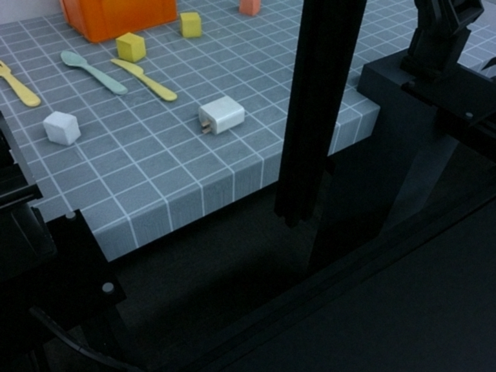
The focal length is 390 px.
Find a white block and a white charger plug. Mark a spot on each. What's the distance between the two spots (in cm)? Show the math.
White block: pixel (58, 123), depth ~ 50.5 cm
White charger plug: pixel (226, 114), depth ~ 53.9 cm
Offset across the image ~ 21.9 cm
Depth offset = 53.9 - 50.5 = 3.4 cm
Distance = sqrt(offset across the image**2 + depth offset**2) = sqrt(21.9**2 + 3.4**2) = 22.2 cm
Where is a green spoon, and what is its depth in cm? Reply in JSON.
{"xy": [119, 88], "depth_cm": 61.3}
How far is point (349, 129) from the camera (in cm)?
60.4
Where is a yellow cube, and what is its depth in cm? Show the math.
Position in the image: (132, 46)
Edges: (117, 49), (144, 45)
Size in pixels = sqrt((144 - 117)**2 + (49 - 45)**2) = 27 px
Physical size ~ 4.7 cm
Distance = focal length * physical size / size in pixels = 390 * 4.7 / 27 = 67.9 cm
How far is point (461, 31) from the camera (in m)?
0.54
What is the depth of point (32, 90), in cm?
61.0
